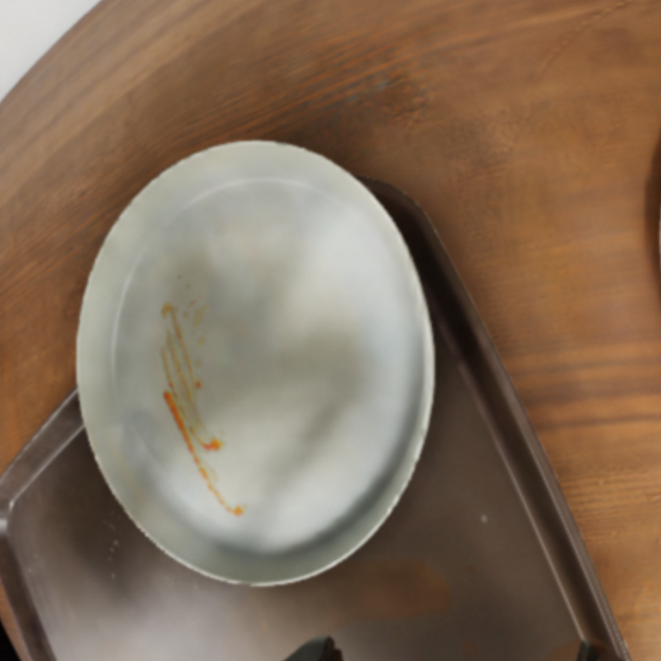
The z-distance from the camera to the pale green plate seen at (248, 374) is 23.3 cm.
The distance from the camera to the surface at (355, 481) exceeds that to the surface at (648, 281) by 4.1 cm.
The range from the camera to the surface at (485, 145) is 20.6 cm.
The distance separating the surface at (355, 481) and the pale green plate seen at (248, 374) is roughly 6.6 cm.
